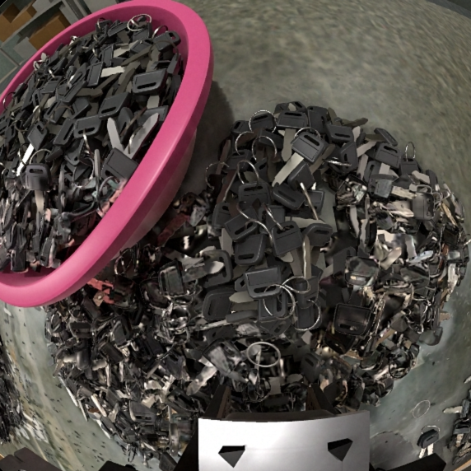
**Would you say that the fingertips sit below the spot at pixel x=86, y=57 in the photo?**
Yes.

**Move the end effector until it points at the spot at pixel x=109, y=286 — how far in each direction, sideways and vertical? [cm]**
Left: 12.8 cm / up: 6.0 cm.

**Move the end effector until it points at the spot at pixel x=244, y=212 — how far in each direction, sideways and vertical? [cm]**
Left: 1.6 cm / up: 12.0 cm.

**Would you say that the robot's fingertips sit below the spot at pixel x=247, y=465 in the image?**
No.

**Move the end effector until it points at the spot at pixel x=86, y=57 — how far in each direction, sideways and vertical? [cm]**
Left: 20.1 cm / up: 30.2 cm.

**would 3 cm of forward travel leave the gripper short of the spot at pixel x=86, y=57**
No.

